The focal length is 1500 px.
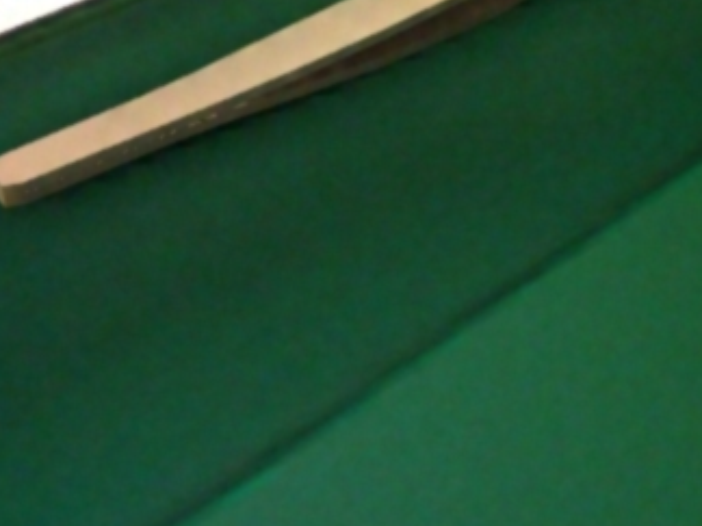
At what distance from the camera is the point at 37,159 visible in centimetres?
19.6

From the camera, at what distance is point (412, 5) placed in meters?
0.22

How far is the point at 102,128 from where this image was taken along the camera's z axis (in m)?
0.20

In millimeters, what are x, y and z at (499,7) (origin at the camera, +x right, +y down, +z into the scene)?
(22, -39, 233)

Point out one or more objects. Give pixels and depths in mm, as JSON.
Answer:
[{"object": "tweezers", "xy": [341, 55], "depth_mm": 215}]

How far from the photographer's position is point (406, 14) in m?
0.22

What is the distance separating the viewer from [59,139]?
0.20 metres

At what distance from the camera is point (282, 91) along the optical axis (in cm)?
21.2

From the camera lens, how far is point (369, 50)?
0.22m

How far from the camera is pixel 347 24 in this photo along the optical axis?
0.22 m

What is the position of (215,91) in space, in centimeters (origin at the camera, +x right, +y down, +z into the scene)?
(-1.9, -2.4, 20.8)
